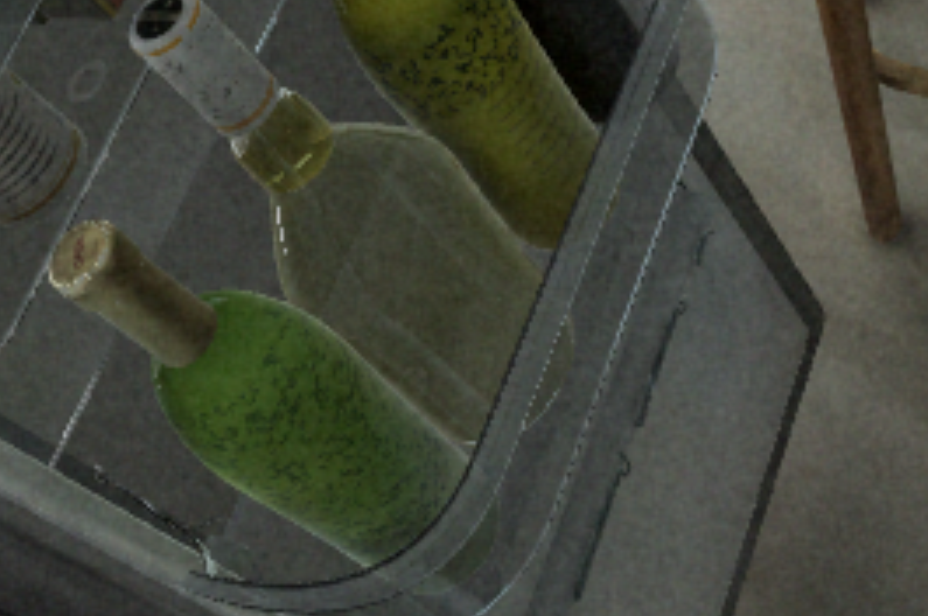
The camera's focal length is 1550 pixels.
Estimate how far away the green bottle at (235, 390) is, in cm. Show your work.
Actual size ≈ 6.6 cm
Edges: (185, 444), (307, 315)
Size in the image = √((307 − 185)² + (444 − 315)²) = 178 px
Depth = focal length × actual size / size in the image = 1550 × 6.6 / 178 = 57.5 cm
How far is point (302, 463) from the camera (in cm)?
58.6
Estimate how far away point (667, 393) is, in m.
1.053
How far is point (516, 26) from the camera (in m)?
0.662
